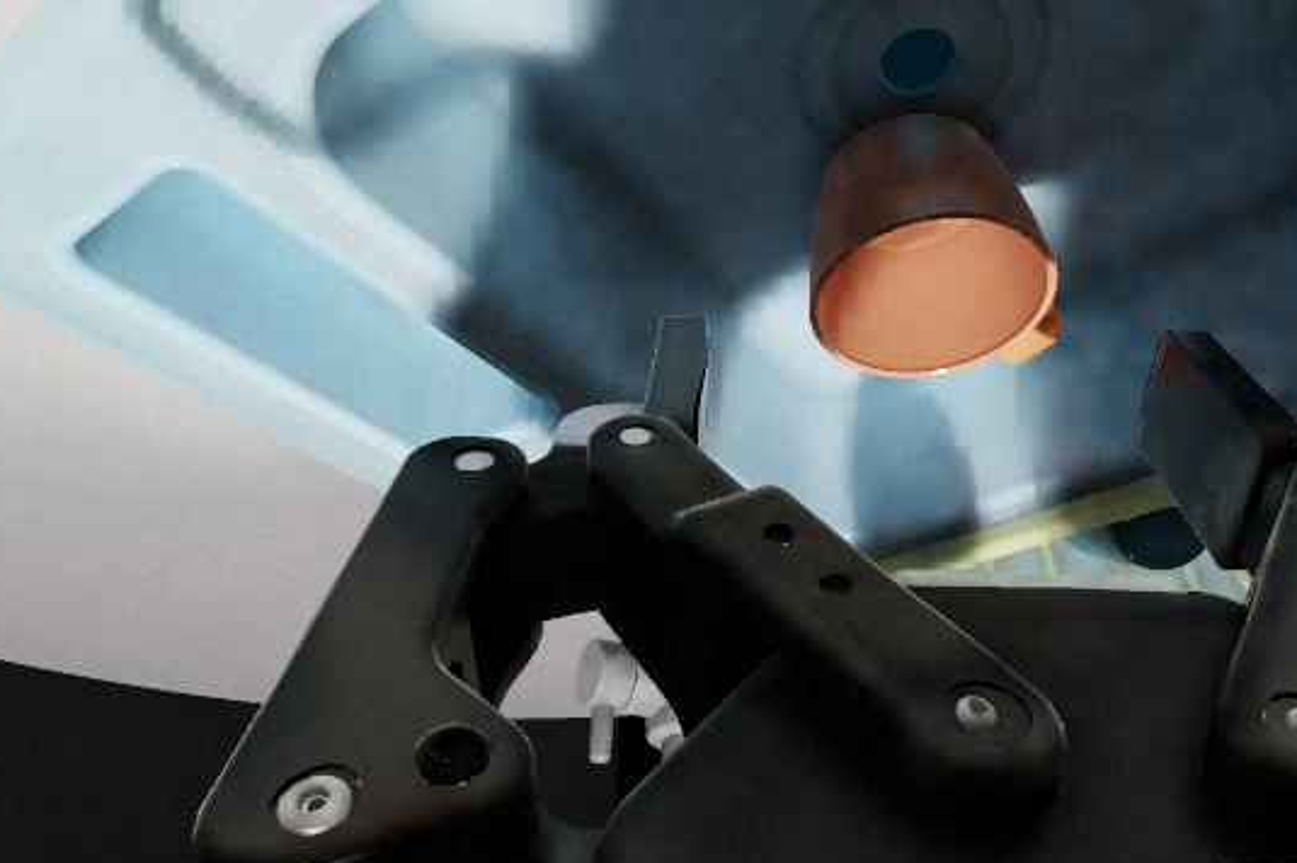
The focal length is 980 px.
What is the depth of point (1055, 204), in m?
0.266
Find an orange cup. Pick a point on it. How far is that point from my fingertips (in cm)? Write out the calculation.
Where the fingertips would meet: at (921, 350), depth ≈ 17.1 cm
Orange cup: at (975, 289), depth ≈ 26.0 cm
Ahead = object depth - fingertip depth = 26.0 - 17.1 = 8.9 cm
Right of the fingertips ≈ 3.1 cm
Down from the fingertips ≈ -2.4 cm
Total distance = √(ahead² + right² + down²) = √(8.9² + 3.1² + (-2.4)²) = 9.7 cm
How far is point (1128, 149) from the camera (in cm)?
25.2
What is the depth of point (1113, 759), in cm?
8.0
